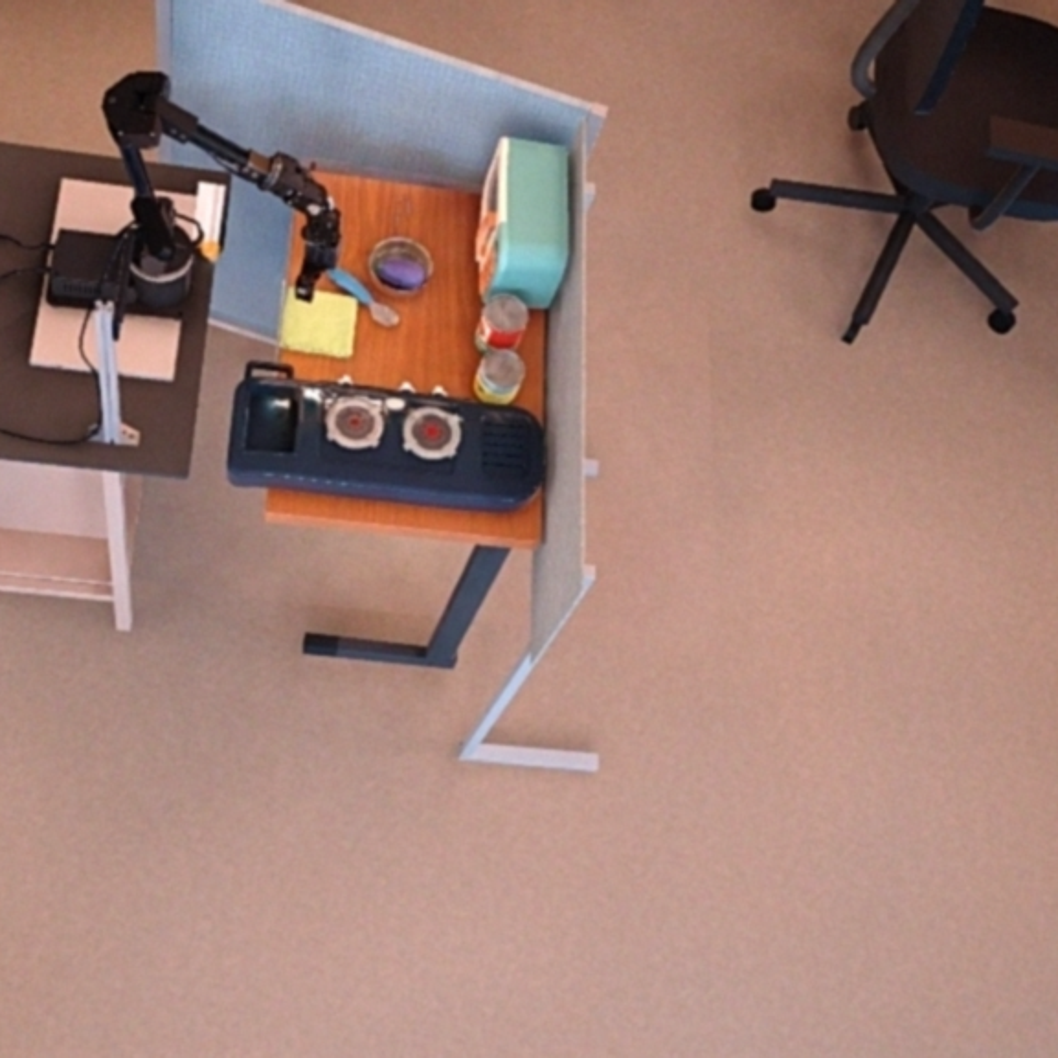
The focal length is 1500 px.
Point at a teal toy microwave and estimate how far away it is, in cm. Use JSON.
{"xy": [528, 245], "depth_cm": 217.9}
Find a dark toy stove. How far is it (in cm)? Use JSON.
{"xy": [434, 432], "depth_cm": 214.9}
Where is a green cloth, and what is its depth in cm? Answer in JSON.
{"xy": [303, 324], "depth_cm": 223.3}
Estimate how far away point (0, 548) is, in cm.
259.5
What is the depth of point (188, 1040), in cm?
249.2
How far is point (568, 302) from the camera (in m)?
2.189
